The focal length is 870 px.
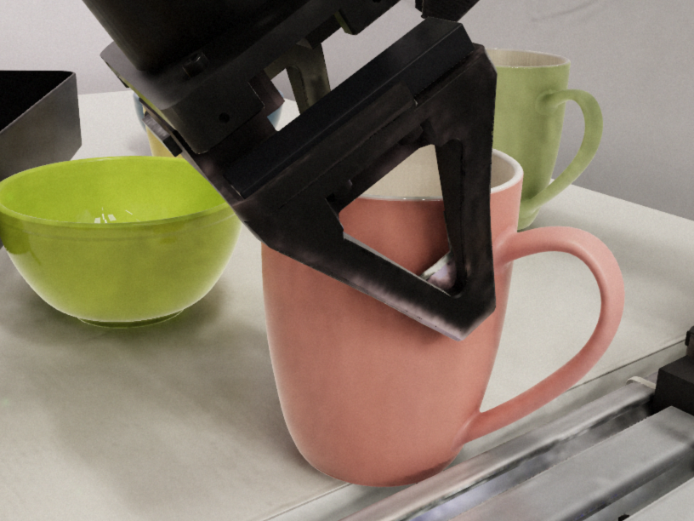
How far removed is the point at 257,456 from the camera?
0.986 feet

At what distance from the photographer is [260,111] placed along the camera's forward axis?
0.659ft

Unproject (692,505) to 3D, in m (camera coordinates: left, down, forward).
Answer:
(-0.103, 0.073, 0.259)

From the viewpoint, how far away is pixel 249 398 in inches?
13.28

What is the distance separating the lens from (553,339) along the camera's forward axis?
0.394 metres

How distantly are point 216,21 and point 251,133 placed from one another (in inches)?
1.17

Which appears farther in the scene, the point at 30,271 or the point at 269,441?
the point at 30,271

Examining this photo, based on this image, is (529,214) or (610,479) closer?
(610,479)

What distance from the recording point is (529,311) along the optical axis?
422 millimetres

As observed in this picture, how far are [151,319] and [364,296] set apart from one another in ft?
0.571

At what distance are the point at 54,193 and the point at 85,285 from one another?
0.292 ft

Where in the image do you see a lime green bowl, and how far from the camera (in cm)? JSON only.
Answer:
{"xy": [89, 257], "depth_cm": 35.0}

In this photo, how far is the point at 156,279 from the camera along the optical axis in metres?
0.363

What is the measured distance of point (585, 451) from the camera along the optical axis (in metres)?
0.284

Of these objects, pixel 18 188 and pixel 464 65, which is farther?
pixel 18 188

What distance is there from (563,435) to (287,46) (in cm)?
16.8

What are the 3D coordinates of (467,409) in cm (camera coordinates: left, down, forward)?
(-3.9, 4.8, 27.9)

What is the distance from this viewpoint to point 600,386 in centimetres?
36.5
